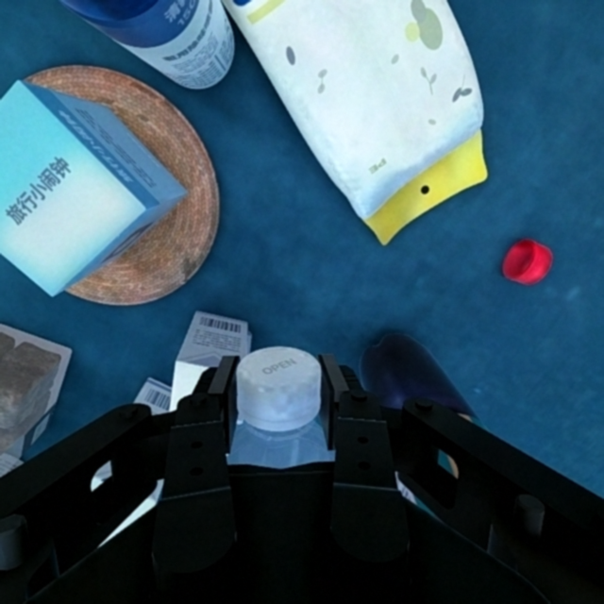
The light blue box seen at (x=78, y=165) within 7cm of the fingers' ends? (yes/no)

no

